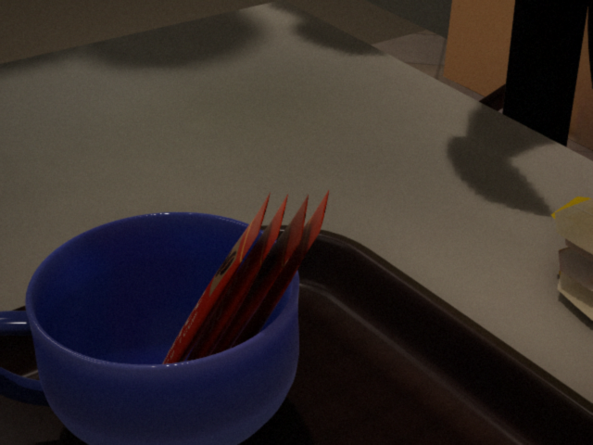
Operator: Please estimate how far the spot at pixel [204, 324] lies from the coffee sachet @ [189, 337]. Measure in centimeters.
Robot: Around 0.8 cm
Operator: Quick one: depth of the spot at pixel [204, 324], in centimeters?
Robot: Around 30.8 cm
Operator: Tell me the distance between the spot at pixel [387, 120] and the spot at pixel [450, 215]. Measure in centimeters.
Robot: Around 10.4 cm
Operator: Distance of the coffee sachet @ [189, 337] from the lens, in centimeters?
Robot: Around 31.2 cm
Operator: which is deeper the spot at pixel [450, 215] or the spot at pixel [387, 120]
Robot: The spot at pixel [387, 120]
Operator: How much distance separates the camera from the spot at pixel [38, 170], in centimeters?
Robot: Around 52.0 cm
